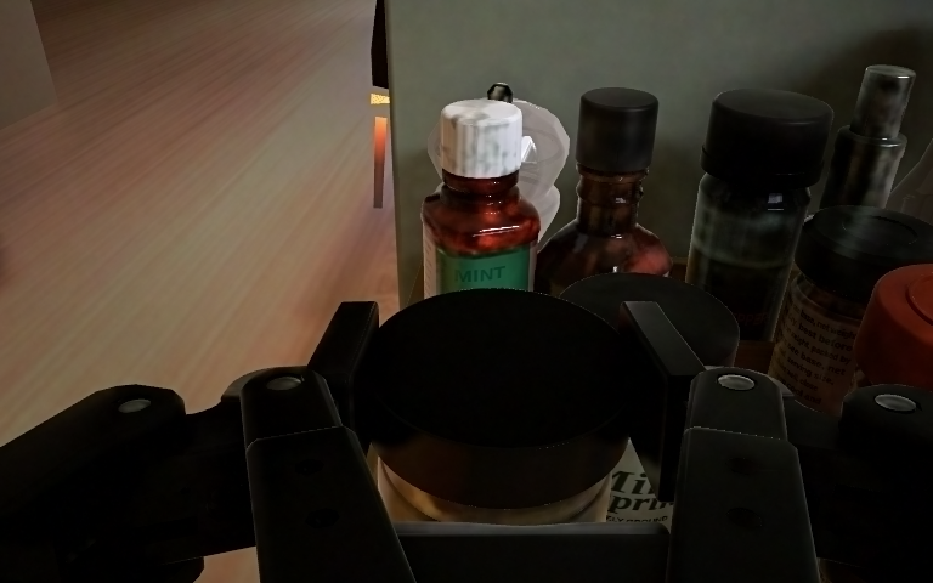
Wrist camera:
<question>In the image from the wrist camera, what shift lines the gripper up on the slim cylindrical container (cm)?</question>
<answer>Right: 14.5 centimeters, then up: 1.4 centimeters</answer>
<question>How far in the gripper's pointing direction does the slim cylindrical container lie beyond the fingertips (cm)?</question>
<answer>14.5 centimeters</answer>
